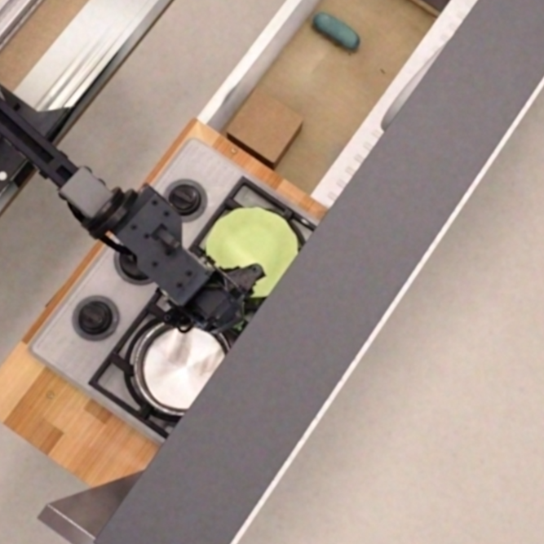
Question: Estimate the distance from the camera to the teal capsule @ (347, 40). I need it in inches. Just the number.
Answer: 44.4

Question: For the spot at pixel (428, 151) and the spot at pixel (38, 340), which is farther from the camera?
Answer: spot at pixel (38, 340)

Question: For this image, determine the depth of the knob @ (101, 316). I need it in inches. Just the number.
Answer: 37.9

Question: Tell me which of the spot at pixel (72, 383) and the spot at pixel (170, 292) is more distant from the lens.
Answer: spot at pixel (72, 383)

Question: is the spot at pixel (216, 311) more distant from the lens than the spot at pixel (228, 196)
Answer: no

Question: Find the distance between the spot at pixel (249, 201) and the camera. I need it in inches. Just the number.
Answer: 39.4

